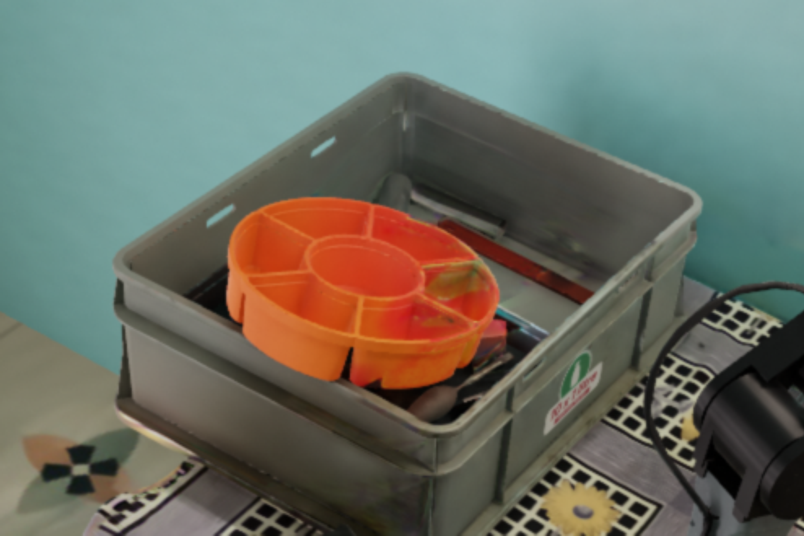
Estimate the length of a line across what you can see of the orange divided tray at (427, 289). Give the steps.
Physical size ≈ 22.8 cm
Opposite edges: (228, 264), (489, 324)
Apparent size = √((489 − 228)² + (324 − 264)²) = 268 px
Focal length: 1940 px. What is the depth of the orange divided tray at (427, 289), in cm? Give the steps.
Distance = focal length × physical size ÷ apparent size = 1940 × 22.8 ÷ 268 = 165.0 cm
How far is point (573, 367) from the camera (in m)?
1.787
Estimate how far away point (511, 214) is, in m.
2.051
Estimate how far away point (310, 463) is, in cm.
171.4
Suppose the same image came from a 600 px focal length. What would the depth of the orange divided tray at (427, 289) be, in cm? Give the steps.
Distance = focal length × physical size ÷ apparent size = 600 × 22.8 ÷ 268 = 51.0 cm
